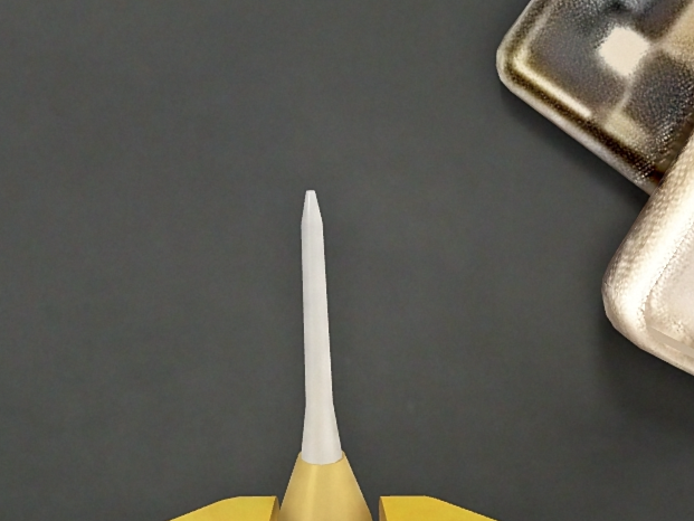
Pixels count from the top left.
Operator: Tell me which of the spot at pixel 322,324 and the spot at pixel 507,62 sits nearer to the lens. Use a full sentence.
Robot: Between the spot at pixel 322,324 and the spot at pixel 507,62, the lens is nearest to the spot at pixel 322,324.
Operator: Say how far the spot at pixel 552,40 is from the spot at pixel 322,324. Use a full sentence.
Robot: In the real scene, the spot at pixel 552,40 and the spot at pixel 322,324 are separated by 0.05 m, point to point.
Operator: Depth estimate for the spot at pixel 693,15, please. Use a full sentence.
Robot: The scene depth at the spot at pixel 693,15 is 0.12 m.
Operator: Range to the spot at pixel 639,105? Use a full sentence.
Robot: Along the camera's viewing axis, the spot at pixel 639,105 is 0.12 m out.
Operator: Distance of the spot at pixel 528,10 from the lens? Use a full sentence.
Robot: The estimated depth of the spot at pixel 528,10 from the camera is 0.12 m.
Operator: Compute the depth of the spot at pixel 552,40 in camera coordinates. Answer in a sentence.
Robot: The distance between the camera and the spot at pixel 552,40 comes out to 0.12 m.
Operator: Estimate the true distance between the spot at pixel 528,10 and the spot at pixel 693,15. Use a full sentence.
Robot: Measured point to point, the spot at pixel 528,10 and the spot at pixel 693,15 are 0.02 m apart.
